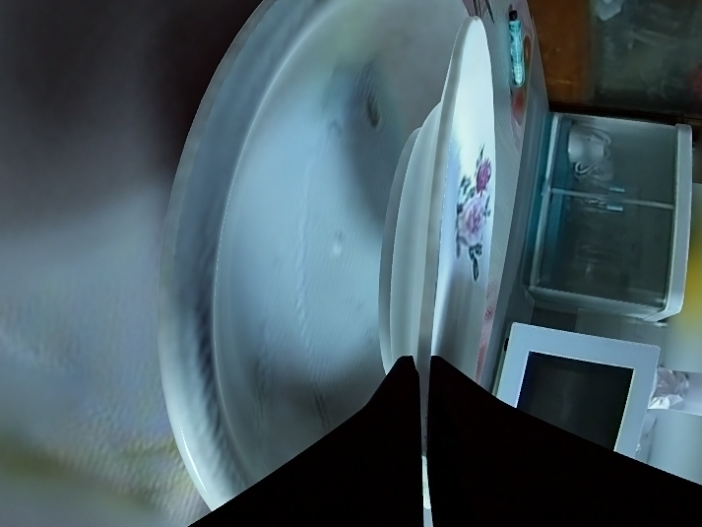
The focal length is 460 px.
alignment move for the cyan lighter @ x=516, y=26 in inches? Answer in a sentence.
=> Lining the jaws up with the cyan lighter @ x=516, y=26 requires a translation of 4.3 inches right and 4.8 inches up.
Is the gripper going to be short of the cyan lighter @ x=516, y=26 even after moving 19 inches in the direction it points? Reply YES or NO.
=> NO
